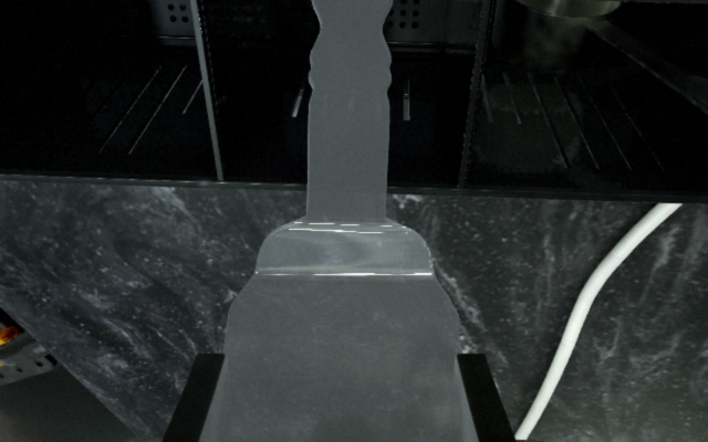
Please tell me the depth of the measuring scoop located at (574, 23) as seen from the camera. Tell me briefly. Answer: The camera is 20.2 centimeters from the measuring scoop located at (574, 23).
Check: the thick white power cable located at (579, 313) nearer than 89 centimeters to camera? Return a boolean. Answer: true
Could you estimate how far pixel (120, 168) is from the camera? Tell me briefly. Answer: 18.4 centimeters.
